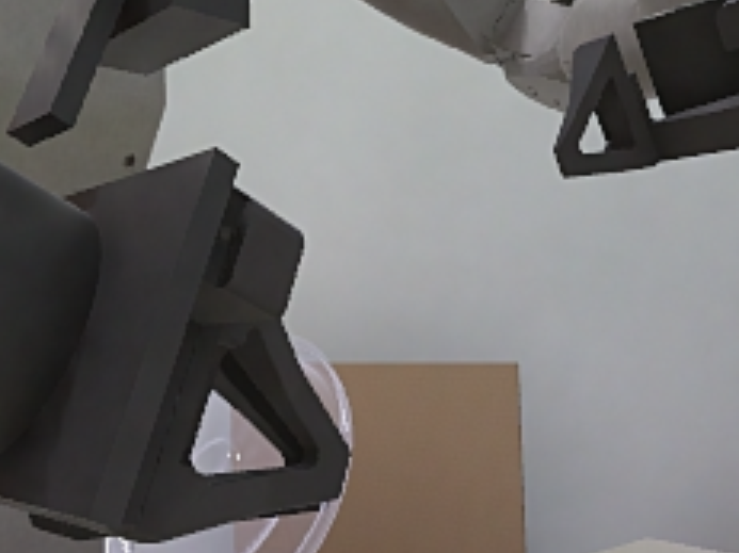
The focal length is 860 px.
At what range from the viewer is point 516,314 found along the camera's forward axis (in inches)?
60.43

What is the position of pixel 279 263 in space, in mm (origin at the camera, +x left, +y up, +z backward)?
(17, 2, -159)

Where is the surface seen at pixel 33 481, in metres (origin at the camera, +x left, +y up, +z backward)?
(0.056, -0.034, -0.136)

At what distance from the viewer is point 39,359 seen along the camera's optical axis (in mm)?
142

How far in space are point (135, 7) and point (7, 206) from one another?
67mm

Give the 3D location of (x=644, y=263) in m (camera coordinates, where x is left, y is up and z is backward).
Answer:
(-0.421, 0.018, -1.451)

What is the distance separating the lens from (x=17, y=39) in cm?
44.9

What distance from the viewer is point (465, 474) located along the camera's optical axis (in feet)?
5.090

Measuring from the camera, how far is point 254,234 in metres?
0.155

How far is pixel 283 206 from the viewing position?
1746mm

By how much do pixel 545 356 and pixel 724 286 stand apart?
28.6 cm

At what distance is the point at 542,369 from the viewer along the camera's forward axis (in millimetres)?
1513

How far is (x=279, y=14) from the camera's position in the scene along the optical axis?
5.785 feet

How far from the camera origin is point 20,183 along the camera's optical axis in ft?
0.495

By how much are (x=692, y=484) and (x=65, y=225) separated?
1.407 meters
